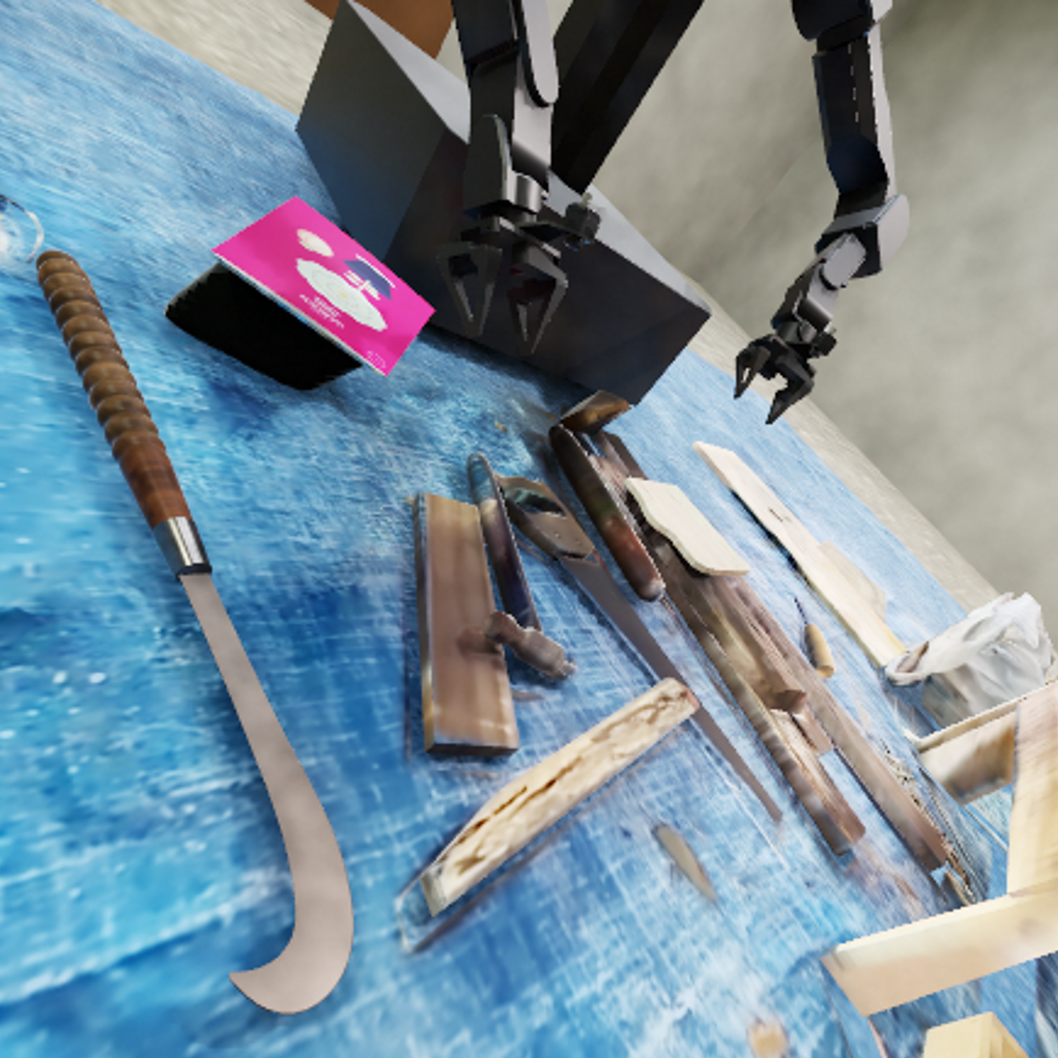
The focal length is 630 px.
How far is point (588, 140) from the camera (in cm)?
103.7
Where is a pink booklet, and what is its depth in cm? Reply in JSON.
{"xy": [303, 252], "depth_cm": 63.7}
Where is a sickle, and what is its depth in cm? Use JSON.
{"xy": [327, 949], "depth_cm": 31.3}
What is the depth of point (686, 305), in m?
1.061
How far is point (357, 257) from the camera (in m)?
0.708
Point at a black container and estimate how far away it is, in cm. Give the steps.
Position in the image: (286, 344)
Opposite edges: (243, 363), (283, 307)
Size in the image = √((283 - 243)² + (363 - 307)²) = 69 px
True size ≈ 6.8 cm
Depth = focal length · true size / size in the image = 630 · 6.8 / 69 = 62.1 cm
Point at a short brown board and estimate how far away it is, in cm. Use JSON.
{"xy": [476, 717], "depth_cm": 47.4}
